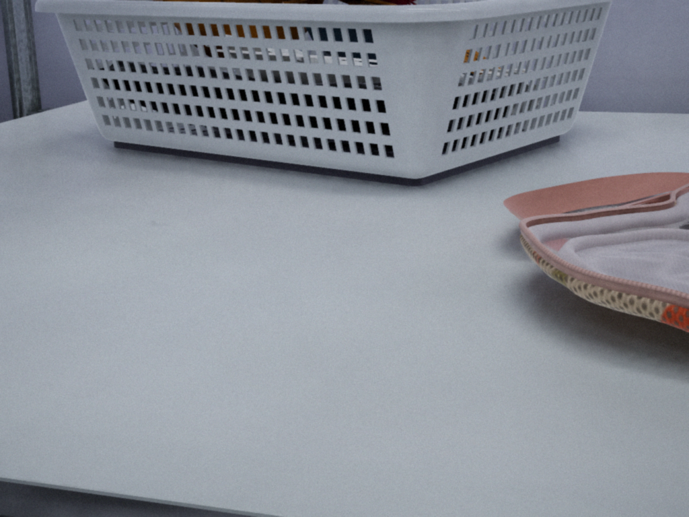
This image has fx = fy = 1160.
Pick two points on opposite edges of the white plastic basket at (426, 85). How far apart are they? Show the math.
Physical size ≈ 34.5 cm
Edge pixels: (84, 93), (583, 93)
Size in pixels = 583 − 84 = 499 px
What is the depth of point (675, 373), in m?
0.380
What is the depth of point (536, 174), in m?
0.698
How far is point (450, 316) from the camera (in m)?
0.442
